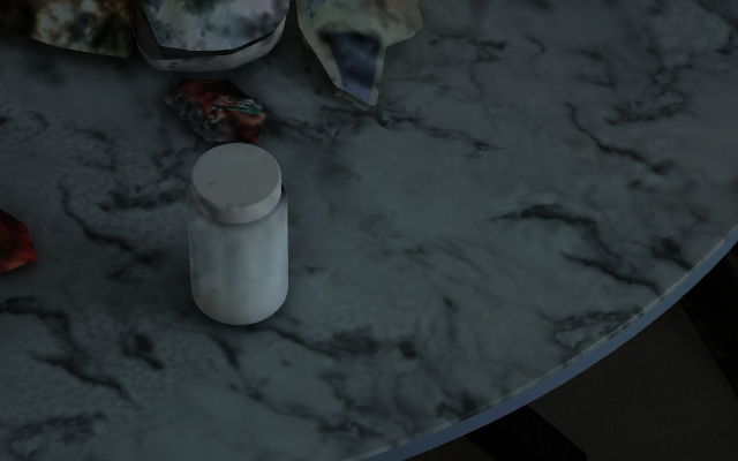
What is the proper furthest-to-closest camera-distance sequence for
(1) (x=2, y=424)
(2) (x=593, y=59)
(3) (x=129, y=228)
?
(2) (x=593, y=59)
(3) (x=129, y=228)
(1) (x=2, y=424)

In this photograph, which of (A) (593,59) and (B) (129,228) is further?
(A) (593,59)

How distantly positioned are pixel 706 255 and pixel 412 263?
0.17 metres

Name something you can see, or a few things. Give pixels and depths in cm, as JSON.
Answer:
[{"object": "red wrapped sweet", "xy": [236, 118], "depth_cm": 137.2}, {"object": "white bottle", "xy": [230, 267], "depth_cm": 124.4}]

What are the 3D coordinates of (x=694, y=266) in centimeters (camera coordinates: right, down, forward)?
(18.2, 2.0, 132.0)

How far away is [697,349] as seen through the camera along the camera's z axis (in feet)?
7.34

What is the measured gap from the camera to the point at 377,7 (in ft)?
4.62

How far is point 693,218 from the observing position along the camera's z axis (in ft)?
4.41

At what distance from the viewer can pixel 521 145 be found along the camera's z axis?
137.8 cm

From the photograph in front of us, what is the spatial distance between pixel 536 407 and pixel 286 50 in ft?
2.74

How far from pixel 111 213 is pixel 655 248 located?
12.07 inches

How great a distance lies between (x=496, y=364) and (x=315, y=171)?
6.74 inches

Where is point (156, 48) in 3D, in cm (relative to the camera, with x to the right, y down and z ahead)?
(-12.8, -10.9, 142.3)

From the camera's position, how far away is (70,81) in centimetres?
140.4

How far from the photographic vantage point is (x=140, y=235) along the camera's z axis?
4.346ft

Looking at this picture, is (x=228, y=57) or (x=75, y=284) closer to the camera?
(x=75, y=284)

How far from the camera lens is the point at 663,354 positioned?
2233 millimetres

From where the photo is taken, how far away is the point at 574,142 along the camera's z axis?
138.1cm
